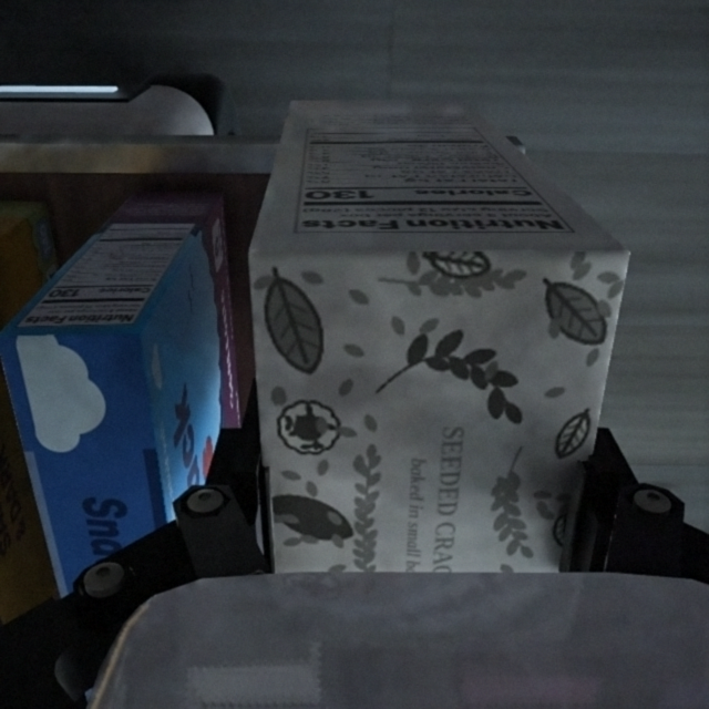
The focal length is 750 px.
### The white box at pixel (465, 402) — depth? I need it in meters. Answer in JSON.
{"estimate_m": 0.142}

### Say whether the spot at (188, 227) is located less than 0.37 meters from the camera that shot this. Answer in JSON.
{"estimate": true}

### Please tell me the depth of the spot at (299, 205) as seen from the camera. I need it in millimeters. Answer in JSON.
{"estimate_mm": 153}

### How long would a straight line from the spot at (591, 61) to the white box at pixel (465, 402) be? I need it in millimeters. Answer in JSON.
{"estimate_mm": 627}

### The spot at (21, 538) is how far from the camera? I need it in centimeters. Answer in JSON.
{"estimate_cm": 28.7}

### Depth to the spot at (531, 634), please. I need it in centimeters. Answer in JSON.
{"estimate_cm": 10.2}

